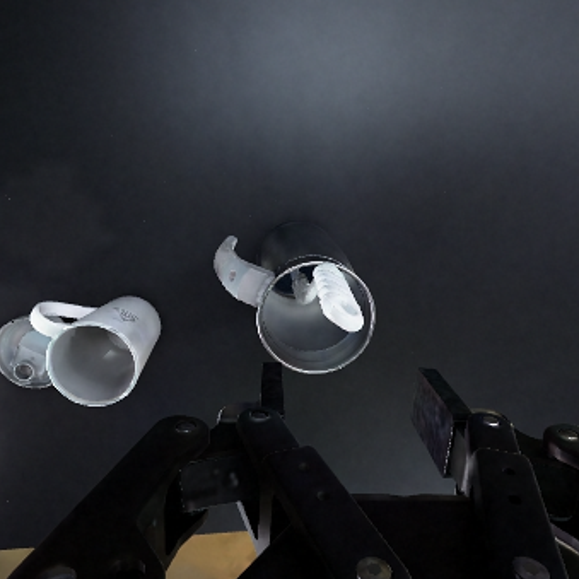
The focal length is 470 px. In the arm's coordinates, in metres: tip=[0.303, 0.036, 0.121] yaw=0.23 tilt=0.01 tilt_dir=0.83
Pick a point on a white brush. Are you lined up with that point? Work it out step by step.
White brush: pixel (335, 286)
Going straight down, the gripper lands at: (310, 285)
Gap right in the picture ≈ 0.006 m
Gap up in the picture ≈ 0.019 m
Picture right, in the arm's axes = (cos(yaw), sin(yaw)) = (cos(0.23), sin(0.23)) = (0.974, 0.228)
Picture up, in the arm's axes = (-sin(yaw), cos(yaw)) = (-0.228, 0.974)
Move = gap right × picture right + gap up × picture up = 0.006 × (0.974, 0.228) + 0.019 × (-0.228, 0.974) = (0.002, 0.020) m
Target = tip + move = (0.303, 0.036) + (0.002, 0.020) = (0.305, 0.056) m
Distance to move = √(0.002² + 0.020²) = 0.02010 m
Lined up (within 0.02 m)? 0.02010 ≥ 0.02, so no
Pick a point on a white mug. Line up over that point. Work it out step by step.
White mug: pixel (127, 327)
Going straight down, the gripper lands at: (310, 285)
Gap right in the picture ≈ -0.163 m
Gap up in the picture ≈ -0.077 m
Picture right, in the arm's axes = (cos(yaw), sin(yaw)) = (cos(0.23), sin(0.23)) = (0.974, 0.228)
Picture up, in the arm's axes = (-sin(yaw), cos(yaw)) = (-0.228, 0.974)
Move = gap right × picture right + gap up × picture up = -0.163 × (0.974, 0.228) + (-0.077) × (-0.228, 0.974) = (-0.141, -0.112) m
Target = tip + move = (0.303, 0.036) + (-0.141, -0.112) = (0.162, -0.076) m
Distance to move = √((-0.141)² + (-0.112)²) = 0.180 m
Lined up to begin with (within 0.02 m)? 0.180 ≥ 0.02, so no
